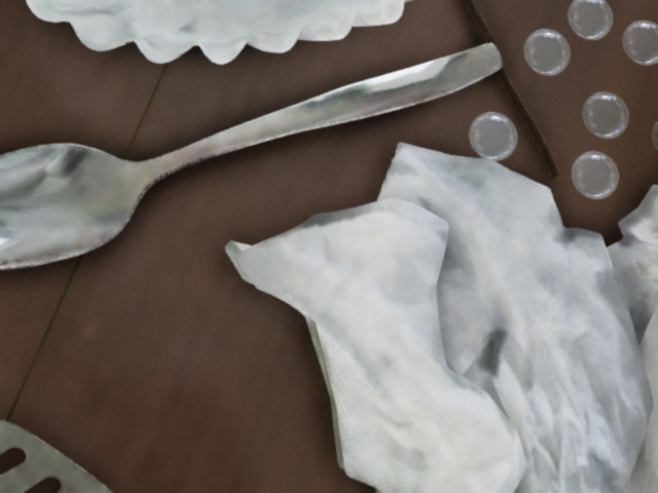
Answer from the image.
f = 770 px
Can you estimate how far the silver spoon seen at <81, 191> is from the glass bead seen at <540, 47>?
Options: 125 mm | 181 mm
181 mm
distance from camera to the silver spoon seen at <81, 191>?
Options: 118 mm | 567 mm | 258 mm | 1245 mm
258 mm
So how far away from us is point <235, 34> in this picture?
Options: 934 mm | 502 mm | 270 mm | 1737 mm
270 mm
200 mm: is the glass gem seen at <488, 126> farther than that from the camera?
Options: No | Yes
Yes
